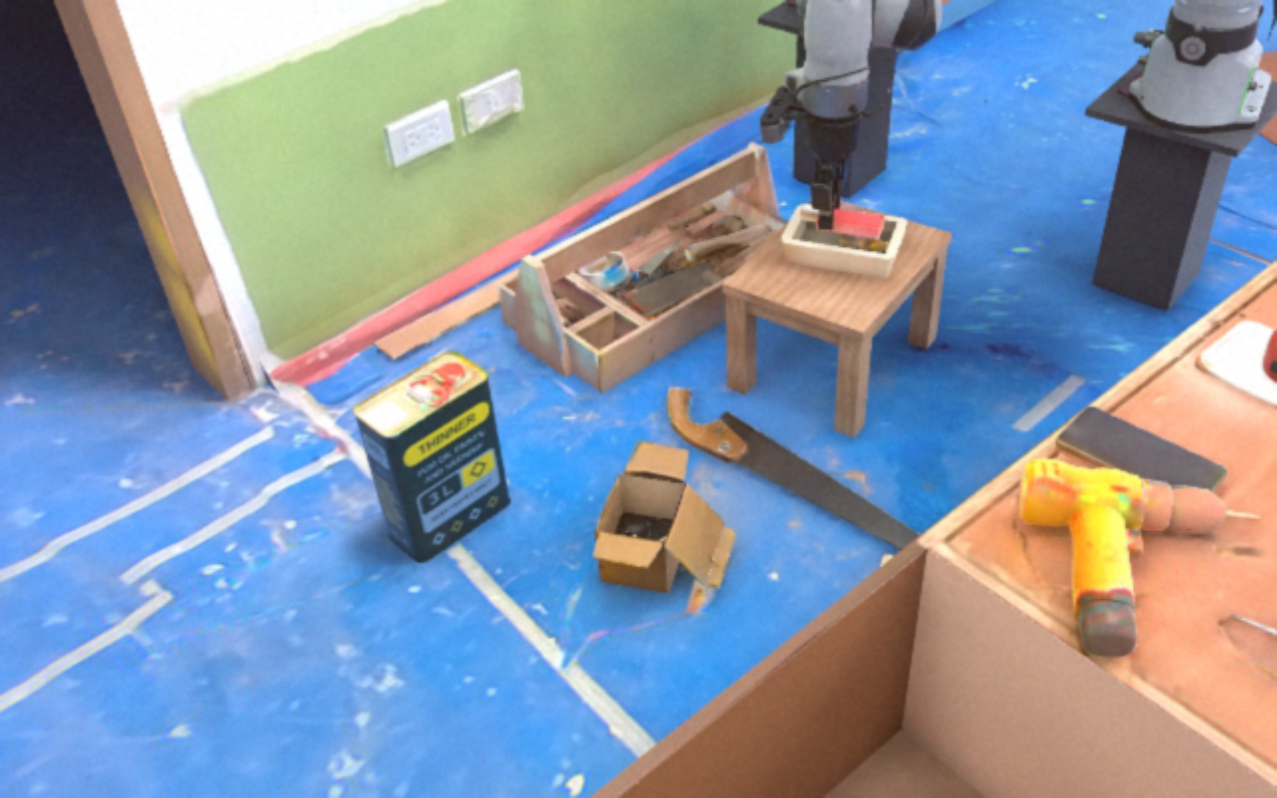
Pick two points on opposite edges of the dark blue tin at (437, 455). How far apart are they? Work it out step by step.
Real span ≈ 17.6 cm
Edge pixels: (371, 474), (498, 439)
Span in pixels = √((498 - 371)² + (474 - 439)²) = 132 px
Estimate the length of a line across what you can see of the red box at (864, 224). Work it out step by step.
Real span ≈ 7.2 cm
Edge pixels: (834, 220), (883, 227)
Span in pixels = √((883 - 834)² + (227 - 220)²) = 49 px
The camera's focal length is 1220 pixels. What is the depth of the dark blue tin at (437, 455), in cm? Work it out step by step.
Depth = focal length · real span / span in pixels = 1220 · 17.6 / 132 = 162.7 cm
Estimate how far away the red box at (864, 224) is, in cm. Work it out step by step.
Depth = focal length · real span / span in pixels = 1220 · 7.2 / 49 = 179.3 cm
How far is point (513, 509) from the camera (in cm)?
174.6
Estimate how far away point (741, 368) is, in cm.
187.5
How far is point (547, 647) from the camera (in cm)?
155.6
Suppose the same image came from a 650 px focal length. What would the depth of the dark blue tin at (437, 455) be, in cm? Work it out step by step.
Depth = focal length · real span / span in pixels = 650 · 17.6 / 132 = 86.7 cm
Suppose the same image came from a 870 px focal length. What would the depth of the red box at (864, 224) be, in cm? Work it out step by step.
Depth = focal length · real span / span in pixels = 870 · 7.2 / 49 = 127.8 cm
